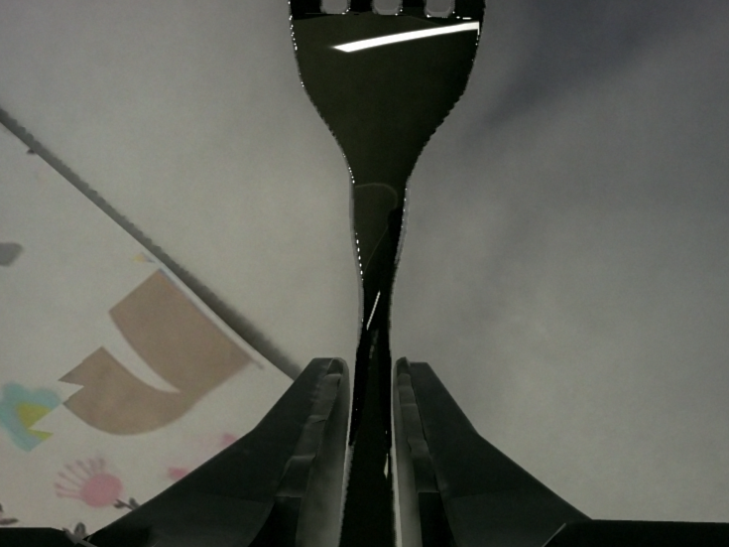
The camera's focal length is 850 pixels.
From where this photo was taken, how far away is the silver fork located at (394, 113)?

roughly 11.9 cm

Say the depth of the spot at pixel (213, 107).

roughly 17.9 cm

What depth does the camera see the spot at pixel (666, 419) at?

roughly 21.8 cm

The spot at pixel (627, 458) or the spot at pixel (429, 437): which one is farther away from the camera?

the spot at pixel (627, 458)

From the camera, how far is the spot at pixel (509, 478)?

roughly 9.2 cm

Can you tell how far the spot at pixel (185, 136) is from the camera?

roughly 18.3 cm

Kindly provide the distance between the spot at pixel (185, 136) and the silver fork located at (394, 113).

roughly 7.7 cm

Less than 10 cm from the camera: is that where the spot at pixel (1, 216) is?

no

